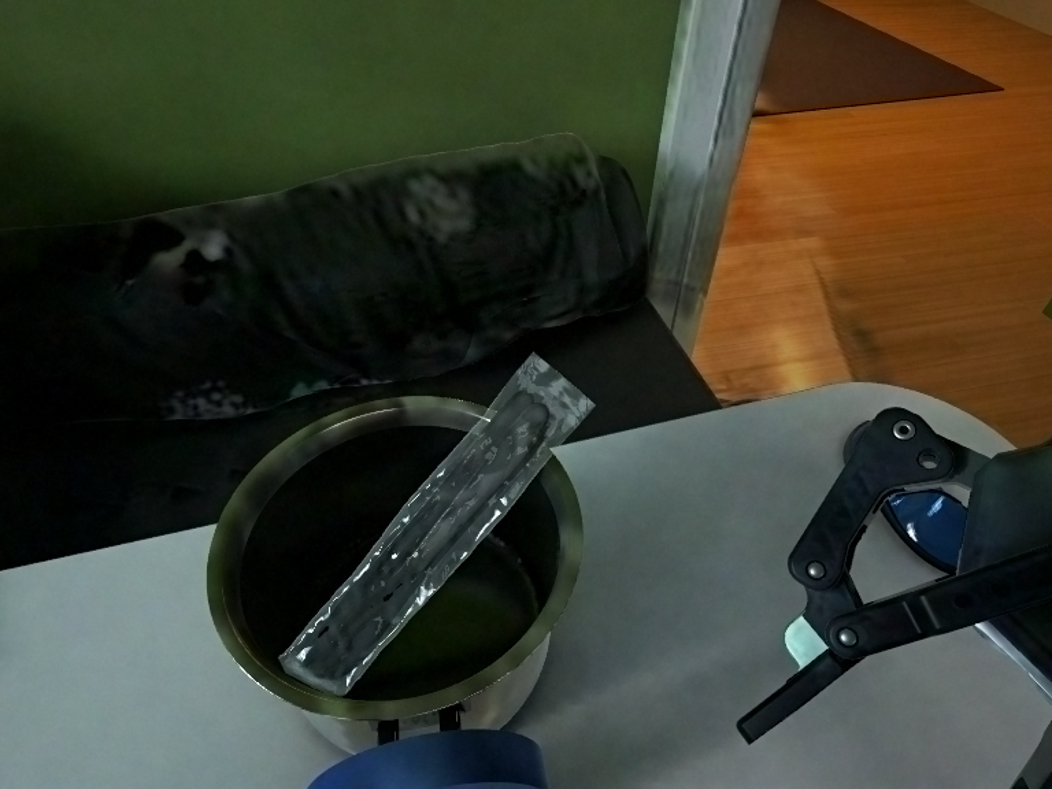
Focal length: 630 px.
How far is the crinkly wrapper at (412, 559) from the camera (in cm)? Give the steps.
Actual size ~ 20.4 cm
Opposite edges: (308, 684), (564, 378)
Size in the image = sqrt((564 - 308)**2 + (684 - 378)**2) = 399 px
Depth = focal length * actual size / size in the image = 630 * 20.4 / 399 = 32.2 cm
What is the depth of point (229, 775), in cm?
31.3
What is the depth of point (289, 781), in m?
0.312
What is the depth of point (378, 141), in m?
0.847
